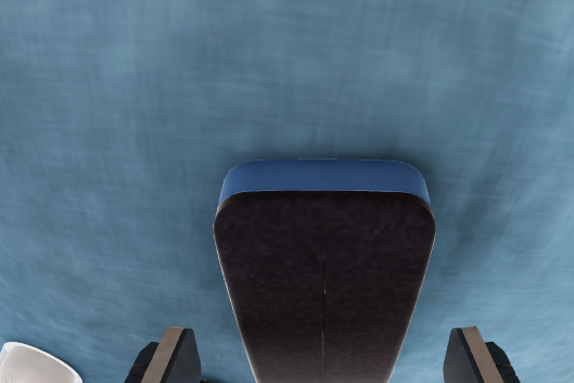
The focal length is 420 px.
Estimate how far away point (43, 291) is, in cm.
15.1
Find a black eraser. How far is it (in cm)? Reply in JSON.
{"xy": [349, 258], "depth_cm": 9.9}
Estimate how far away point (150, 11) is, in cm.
8.1
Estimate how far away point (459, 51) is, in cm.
8.7
